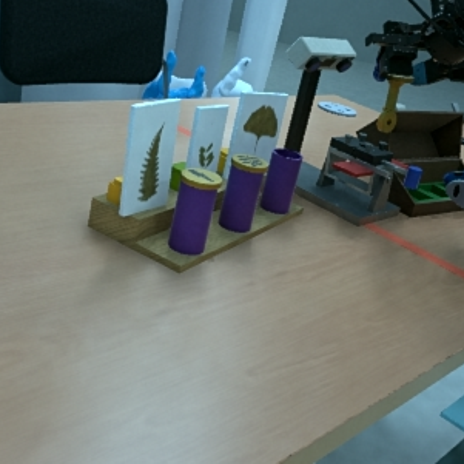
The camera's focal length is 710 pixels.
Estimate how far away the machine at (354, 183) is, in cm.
91.4
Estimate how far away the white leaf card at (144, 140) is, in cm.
69.1
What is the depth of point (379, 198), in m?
0.89
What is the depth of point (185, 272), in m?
0.66
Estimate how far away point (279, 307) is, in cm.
63.9
